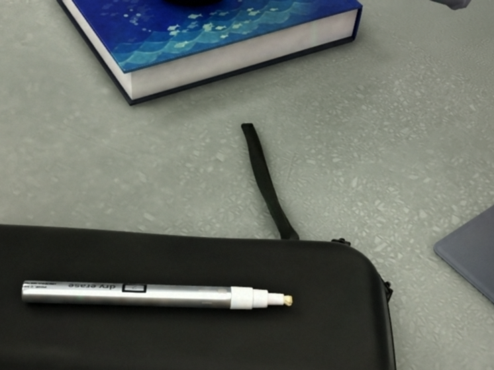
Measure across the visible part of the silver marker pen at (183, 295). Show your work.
True size ≈ 12.8 cm
Edges: (21, 291), (291, 299)
Size in the image = sqrt((291 - 21)^2 + (299 - 291)^2) = 270 px
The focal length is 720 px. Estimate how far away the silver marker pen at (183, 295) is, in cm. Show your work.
Depth = focal length * true size / size in the image = 720 * 12.8 / 270 = 34.1 cm
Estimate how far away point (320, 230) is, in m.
0.461
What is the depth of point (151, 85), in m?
0.527
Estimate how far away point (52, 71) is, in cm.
54.8
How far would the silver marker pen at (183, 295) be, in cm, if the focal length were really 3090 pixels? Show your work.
Depth = focal length * true size / size in the image = 3090 * 12.8 / 270 = 146.5 cm
